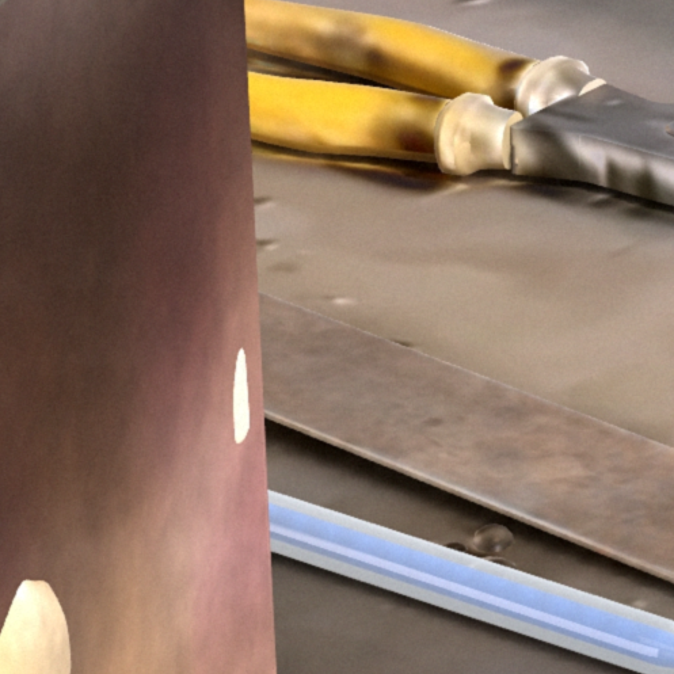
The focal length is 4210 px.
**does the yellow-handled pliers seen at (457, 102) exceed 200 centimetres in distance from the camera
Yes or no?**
no

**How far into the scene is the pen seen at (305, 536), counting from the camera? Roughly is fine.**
74 centimetres

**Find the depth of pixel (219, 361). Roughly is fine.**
65 centimetres

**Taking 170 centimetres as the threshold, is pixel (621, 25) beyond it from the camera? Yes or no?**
no

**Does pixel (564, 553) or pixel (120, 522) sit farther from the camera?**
pixel (564, 553)

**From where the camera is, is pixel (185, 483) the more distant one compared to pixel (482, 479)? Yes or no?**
no

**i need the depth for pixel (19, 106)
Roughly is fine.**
56 centimetres

